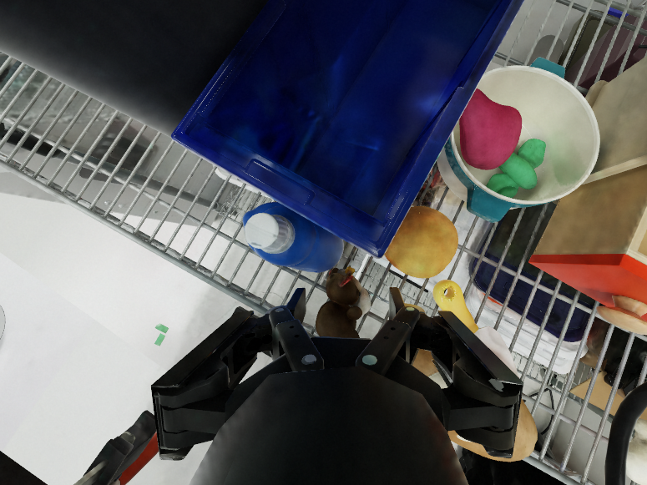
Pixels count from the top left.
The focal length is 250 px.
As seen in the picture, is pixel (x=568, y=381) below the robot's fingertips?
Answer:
Yes.
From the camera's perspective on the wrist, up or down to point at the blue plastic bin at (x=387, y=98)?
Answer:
Shift up.
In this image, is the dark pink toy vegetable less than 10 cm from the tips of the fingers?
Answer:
No
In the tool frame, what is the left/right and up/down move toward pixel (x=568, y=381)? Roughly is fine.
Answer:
Roughly 21 cm to the right and 9 cm down.
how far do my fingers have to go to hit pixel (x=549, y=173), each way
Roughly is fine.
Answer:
20 cm to the right, 10 cm up and 6 cm forward in the hand's frame.
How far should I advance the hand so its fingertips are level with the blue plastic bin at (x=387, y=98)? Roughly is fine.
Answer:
About 10 cm.
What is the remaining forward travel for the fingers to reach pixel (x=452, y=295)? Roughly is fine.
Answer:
3 cm more.
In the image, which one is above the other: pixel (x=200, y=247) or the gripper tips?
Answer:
Pixel (x=200, y=247) appears above the gripper tips in the image.
